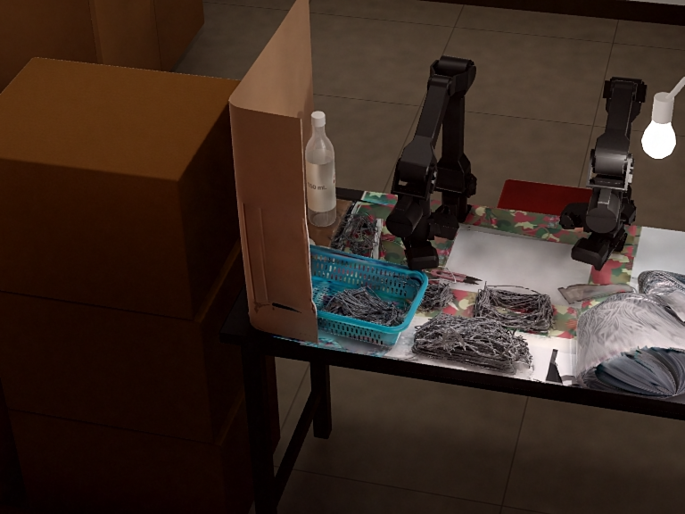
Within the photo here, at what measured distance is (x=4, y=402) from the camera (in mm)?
3463

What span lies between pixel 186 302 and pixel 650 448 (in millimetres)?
1352

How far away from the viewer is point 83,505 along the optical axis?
3426mm

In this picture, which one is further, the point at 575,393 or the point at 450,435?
the point at 450,435

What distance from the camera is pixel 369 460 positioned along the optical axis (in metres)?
3.621

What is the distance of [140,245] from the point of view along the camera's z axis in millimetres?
2887

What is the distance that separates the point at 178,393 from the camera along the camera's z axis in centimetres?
311.2

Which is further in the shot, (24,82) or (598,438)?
(598,438)

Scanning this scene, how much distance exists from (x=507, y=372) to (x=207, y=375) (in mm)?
680

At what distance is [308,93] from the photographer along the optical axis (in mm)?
3091

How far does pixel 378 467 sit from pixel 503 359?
935 millimetres

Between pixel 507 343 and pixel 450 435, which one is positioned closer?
pixel 507 343

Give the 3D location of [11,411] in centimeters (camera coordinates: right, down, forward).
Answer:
(-76.2, 35.6, 329.3)

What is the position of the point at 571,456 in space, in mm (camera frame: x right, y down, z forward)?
(577, 503, 3612)

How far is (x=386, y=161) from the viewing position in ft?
15.511

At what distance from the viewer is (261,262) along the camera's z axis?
9.081ft

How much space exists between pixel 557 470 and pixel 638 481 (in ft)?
0.654
